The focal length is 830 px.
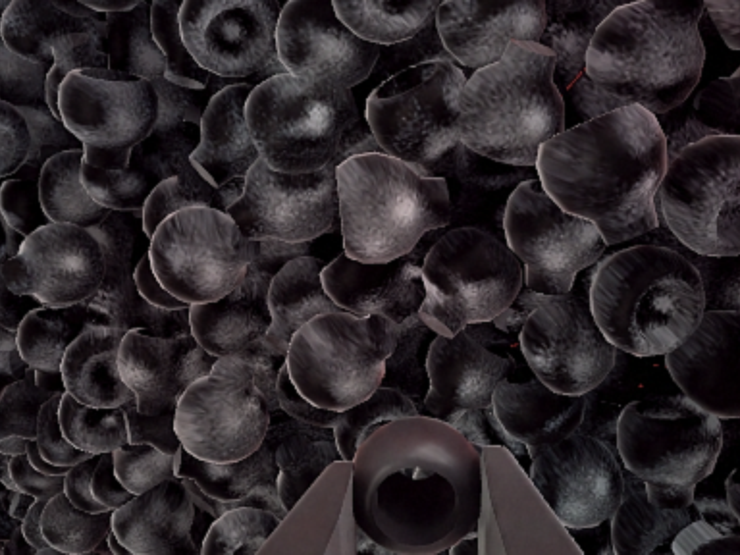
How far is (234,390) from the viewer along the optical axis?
0.503 feet

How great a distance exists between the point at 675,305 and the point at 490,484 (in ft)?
0.184

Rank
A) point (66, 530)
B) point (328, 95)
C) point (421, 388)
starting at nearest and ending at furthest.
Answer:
point (328, 95)
point (421, 388)
point (66, 530)

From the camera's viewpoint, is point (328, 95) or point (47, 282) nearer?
point (328, 95)

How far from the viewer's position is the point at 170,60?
0.154 meters

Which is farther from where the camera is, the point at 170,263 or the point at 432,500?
the point at 170,263

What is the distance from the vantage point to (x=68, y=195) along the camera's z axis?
182mm

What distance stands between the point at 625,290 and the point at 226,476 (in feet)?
0.315

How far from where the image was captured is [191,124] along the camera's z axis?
174mm

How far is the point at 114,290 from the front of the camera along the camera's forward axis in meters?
0.188

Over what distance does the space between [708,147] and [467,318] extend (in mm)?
49

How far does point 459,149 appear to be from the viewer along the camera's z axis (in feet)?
0.445

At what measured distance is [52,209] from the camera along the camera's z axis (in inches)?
7.22

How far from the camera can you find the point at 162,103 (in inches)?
6.98

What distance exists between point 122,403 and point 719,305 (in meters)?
0.123

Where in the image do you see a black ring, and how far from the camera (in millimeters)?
[457,482], 101 millimeters

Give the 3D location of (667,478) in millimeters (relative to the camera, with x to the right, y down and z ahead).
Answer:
(50, 34, 136)

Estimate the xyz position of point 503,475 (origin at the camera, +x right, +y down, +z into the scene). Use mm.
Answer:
(15, 22, 93)
